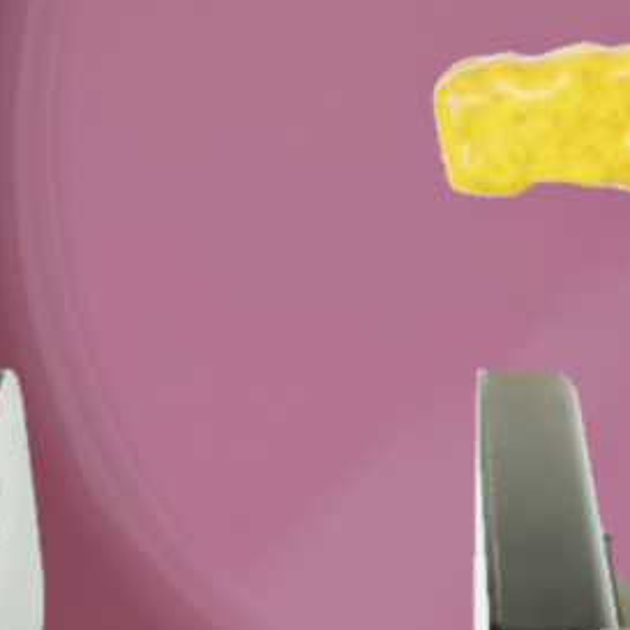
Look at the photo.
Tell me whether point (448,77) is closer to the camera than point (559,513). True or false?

False.

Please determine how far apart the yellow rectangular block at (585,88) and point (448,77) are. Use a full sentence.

The straight-line distance between the yellow rectangular block at (585,88) and point (448,77) is 1.3 centimetres.

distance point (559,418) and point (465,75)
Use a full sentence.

The distance from point (559,418) to point (465,75) is 5.9 centimetres.

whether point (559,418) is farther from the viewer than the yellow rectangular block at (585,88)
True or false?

False.

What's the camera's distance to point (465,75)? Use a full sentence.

Along the camera's viewing axis, point (465,75) is 15.9 centimetres out.

